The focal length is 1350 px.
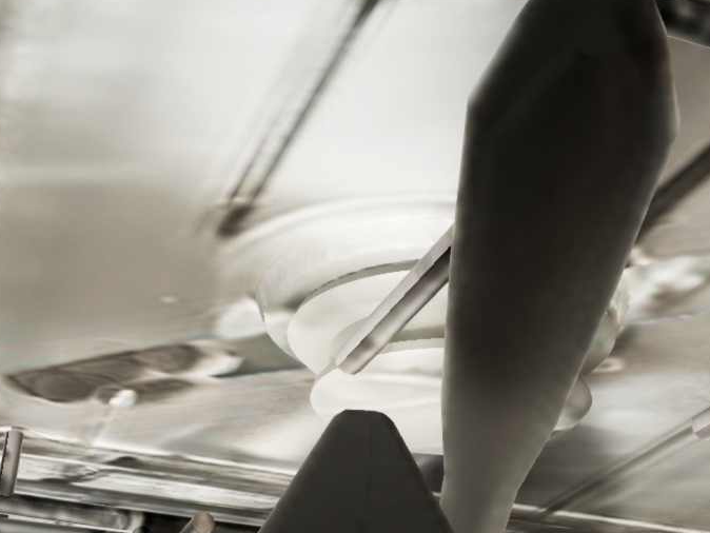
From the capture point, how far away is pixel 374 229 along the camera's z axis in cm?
23.2

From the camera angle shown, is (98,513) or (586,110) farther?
(98,513)

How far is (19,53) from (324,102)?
4.5 cm

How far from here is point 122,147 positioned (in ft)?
0.705

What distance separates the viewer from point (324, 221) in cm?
23.4

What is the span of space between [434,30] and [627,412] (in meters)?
0.152

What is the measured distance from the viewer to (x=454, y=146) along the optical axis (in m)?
0.211

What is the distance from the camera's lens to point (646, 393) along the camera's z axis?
30.1cm

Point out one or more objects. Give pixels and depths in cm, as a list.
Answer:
- dark cooking utensil (598, 97): 10.9 cm

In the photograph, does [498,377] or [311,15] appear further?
[311,15]

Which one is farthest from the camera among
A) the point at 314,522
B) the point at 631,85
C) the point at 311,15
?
the point at 311,15

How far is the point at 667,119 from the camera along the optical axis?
116 mm

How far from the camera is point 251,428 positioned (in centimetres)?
32.9

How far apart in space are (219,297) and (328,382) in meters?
0.034

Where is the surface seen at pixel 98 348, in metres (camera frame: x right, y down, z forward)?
(-0.054, 0.017, 0.288)

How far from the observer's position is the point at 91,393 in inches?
12.29

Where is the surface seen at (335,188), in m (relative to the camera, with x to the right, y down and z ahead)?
(-0.003, -0.013, 0.224)

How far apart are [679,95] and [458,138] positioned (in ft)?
0.112
